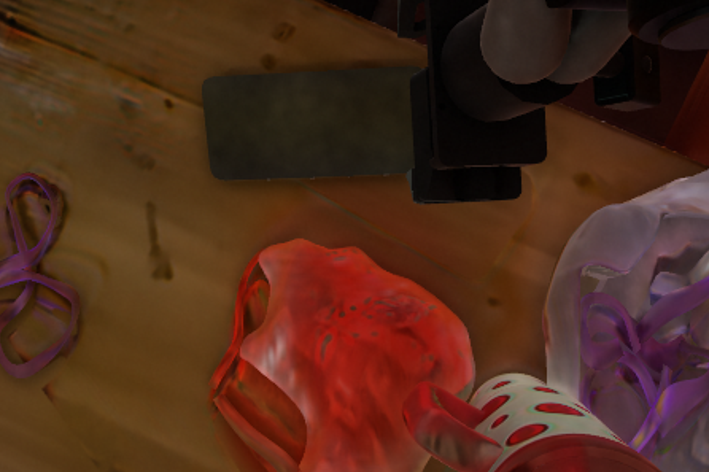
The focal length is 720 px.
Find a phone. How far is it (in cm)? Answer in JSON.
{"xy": [293, 142], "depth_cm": 54.8}
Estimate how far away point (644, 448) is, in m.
0.514
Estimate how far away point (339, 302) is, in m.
0.522
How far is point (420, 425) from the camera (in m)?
0.366
